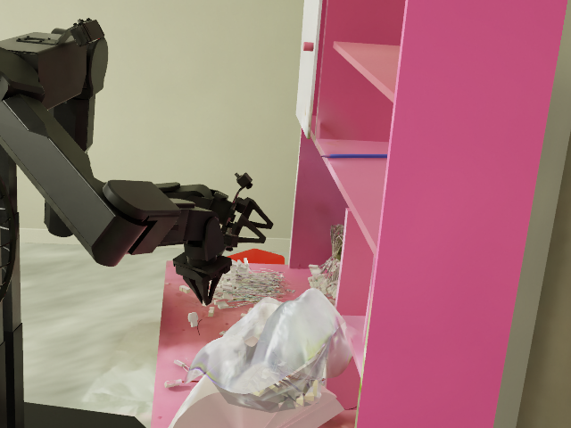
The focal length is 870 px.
The camera is separated from the large clear bag near (297, 334) by 1.26 metres.
The surface at (39, 68) appears at a camera distance of 1.58 metres.
Comparing the cupboard door near (312, 25) with the surface at (61, 180), the object at greater depth is the cupboard door near (312, 25).
Comparing how far the surface at (317, 40) and the surface at (16, 420) are from the camera, the farther is the surface at (16, 420).
